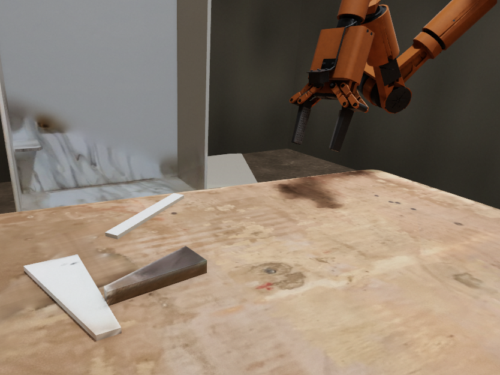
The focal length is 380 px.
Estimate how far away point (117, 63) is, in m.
1.974
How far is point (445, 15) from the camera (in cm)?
76.4
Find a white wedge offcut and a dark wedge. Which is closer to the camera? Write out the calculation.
White wedge offcut: pixel (104, 324), depth ≈ 34.7 cm
Dark wedge: pixel (150, 279), depth ≈ 40.3 cm
Comparison: 34.7 < 40.3
Closer to the camera: white wedge offcut
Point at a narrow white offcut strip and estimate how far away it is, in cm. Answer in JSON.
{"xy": [155, 209], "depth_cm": 61.3}
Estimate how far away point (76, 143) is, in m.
2.020
